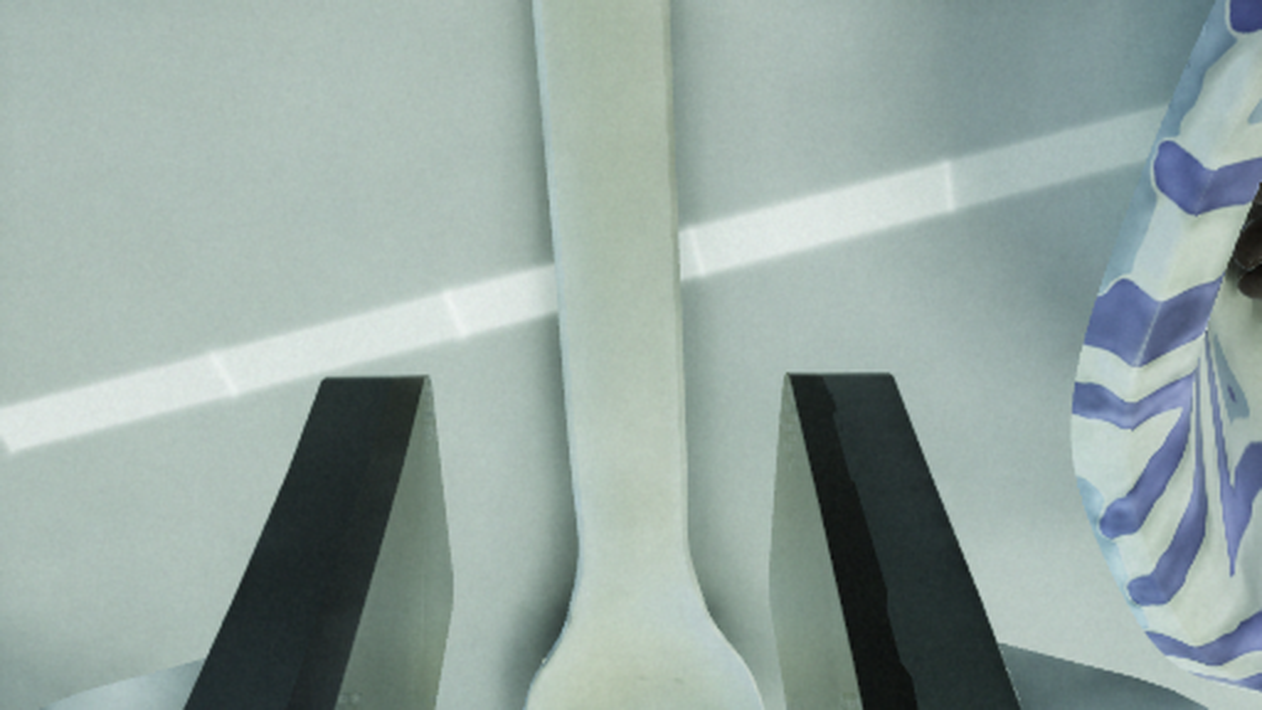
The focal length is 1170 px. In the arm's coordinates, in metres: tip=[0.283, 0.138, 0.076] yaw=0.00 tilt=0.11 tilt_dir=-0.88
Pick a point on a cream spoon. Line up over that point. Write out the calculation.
Cream spoon: at (605, 639)
Going straight down, the gripper lands at: (589, 180)
Gap right in the picture ~ 0.001 m
Gap up in the picture ~ -0.072 m
Picture right, in the arm's axes = (cos(yaw), sin(yaw)) = (cos(0.00), sin(0.00)) = (1.000, 0.000)
Picture up, in the arm's axes = (-sin(yaw), cos(yaw)) = (0.000, 1.000)
Move = gap right * picture right + gap up * picture up = 0.001 * (1.000, 0.000) + (-0.072) * (0.000, 1.000) = (0.001, -0.072) m
Goal = tip + move = (0.283, 0.138) + (0.001, -0.072) = (0.284, 0.066) m
Length of the move = sqrt(0.001**2 + (-0.072)**2) = 0.072 m
Lined up before moving (within 0.02 m)? 0.072 >= 0.02, so no
